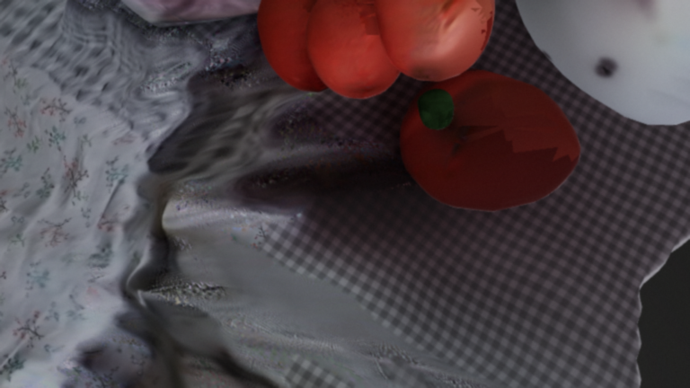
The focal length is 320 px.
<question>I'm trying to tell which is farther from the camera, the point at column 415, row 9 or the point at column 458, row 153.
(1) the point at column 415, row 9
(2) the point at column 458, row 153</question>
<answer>(2)</answer>
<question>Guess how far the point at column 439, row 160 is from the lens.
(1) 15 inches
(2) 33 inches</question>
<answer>(1)</answer>
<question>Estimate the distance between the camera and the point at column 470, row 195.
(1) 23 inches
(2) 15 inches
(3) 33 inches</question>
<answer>(2)</answer>
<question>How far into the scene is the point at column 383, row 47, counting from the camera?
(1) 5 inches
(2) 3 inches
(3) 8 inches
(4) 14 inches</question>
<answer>(4)</answer>
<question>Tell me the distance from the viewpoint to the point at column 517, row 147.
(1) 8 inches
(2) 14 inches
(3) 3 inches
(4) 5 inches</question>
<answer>(2)</answer>
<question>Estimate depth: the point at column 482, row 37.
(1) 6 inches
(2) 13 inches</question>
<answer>(2)</answer>
